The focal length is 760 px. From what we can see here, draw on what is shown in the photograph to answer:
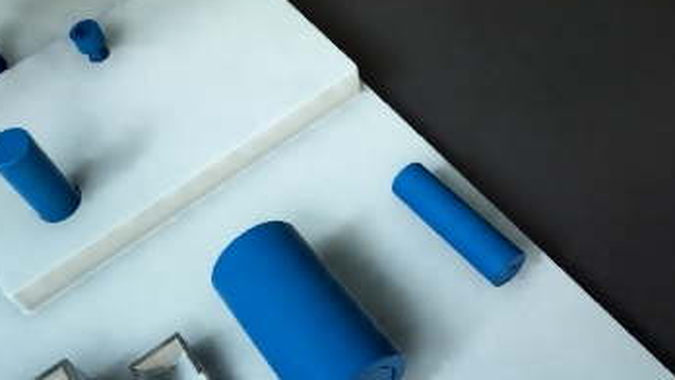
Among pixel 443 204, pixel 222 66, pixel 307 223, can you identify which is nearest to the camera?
pixel 443 204

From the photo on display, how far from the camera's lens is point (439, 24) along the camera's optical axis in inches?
12.56

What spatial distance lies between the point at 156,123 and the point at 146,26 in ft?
0.18

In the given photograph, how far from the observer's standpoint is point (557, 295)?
0.779 feet

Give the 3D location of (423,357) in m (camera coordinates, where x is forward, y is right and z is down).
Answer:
(0.234, 0.027, 0.052)

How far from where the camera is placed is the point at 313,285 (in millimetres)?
219

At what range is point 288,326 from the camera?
213mm

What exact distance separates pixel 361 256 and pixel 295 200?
3.5 cm

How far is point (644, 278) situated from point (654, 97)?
7.4 cm

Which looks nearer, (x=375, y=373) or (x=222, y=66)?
(x=375, y=373)

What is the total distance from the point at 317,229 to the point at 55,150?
0.11 m

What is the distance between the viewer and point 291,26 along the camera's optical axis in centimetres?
30.5

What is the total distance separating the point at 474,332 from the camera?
236 millimetres

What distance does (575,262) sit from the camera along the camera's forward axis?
9.82 inches

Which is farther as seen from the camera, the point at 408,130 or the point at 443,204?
the point at 408,130

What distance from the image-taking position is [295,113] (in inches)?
11.11

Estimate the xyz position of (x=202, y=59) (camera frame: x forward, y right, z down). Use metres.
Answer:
(0.304, -0.054, -0.052)
